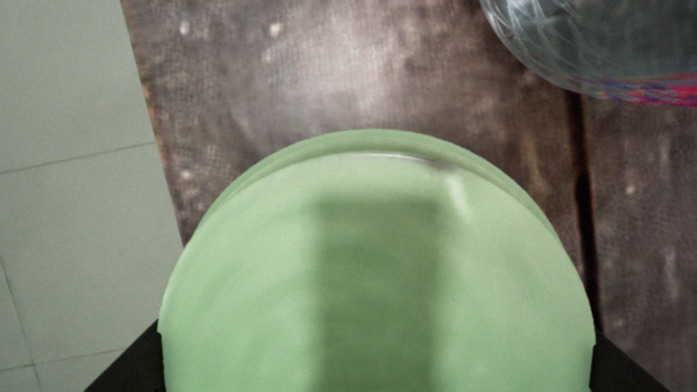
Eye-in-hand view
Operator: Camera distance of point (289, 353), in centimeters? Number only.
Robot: 11.2
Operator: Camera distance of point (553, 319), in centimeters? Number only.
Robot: 10.7
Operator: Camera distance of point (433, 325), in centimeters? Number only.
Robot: 10.9
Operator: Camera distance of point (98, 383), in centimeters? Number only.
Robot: 9.6
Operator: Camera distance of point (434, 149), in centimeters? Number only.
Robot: 11.2
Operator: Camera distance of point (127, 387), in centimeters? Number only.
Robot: 9.7
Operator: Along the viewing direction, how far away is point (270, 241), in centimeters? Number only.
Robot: 10.7
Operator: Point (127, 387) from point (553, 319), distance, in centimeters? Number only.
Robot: 8.3
